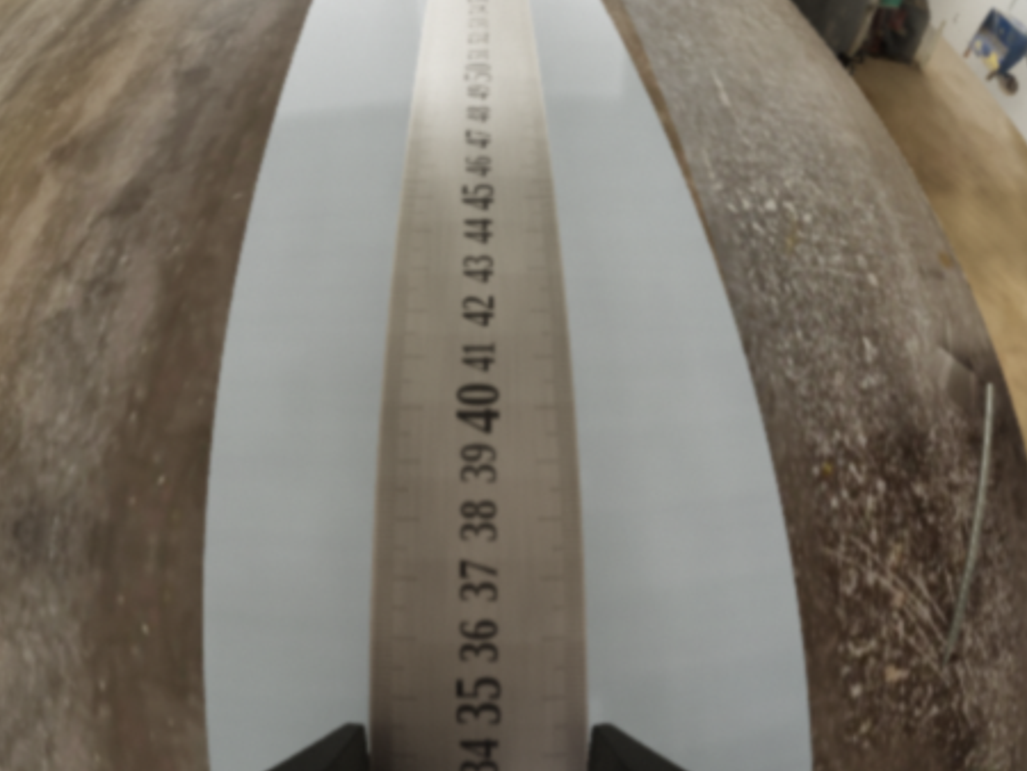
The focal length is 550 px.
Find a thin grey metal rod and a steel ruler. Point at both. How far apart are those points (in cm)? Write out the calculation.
Thin grey metal rod: pixel (982, 471), depth ≈ 16.2 cm
Steel ruler: pixel (478, 427), depth ≈ 9.6 cm
Gap in the image plane ≈ 21.4 cm
Depth gap = 16.2 - 9.6 = 6.6 cm
Total distance = √(gap in the image plane² + depth gap²) = √(21.4² + 6.6²) = 22.4 cm
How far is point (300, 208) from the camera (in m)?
0.21
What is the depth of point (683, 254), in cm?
20.2
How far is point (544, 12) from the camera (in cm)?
28.1
